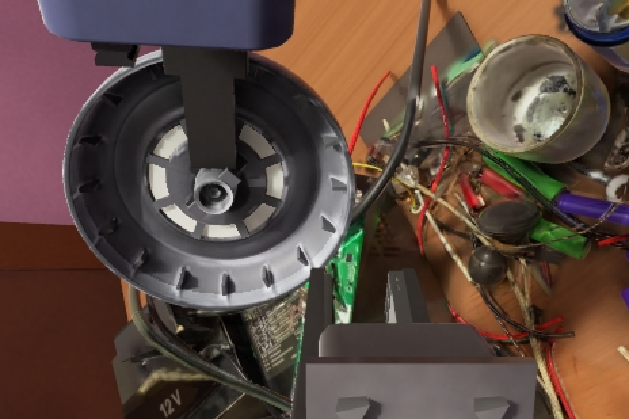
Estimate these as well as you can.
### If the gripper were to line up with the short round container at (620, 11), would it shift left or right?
Pretty sure it's right.

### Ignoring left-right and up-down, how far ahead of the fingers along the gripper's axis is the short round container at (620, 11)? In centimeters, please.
Estimated 24.6 centimeters.

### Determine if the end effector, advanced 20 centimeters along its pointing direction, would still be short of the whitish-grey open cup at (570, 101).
yes

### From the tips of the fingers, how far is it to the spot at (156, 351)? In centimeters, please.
About 34.6 centimeters straight-line.

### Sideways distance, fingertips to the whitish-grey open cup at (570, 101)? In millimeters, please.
Roughly 175 millimeters right for the whitish-grey open cup at (570, 101).

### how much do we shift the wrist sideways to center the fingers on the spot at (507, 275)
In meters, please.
My estimate is 0.138 meters right.

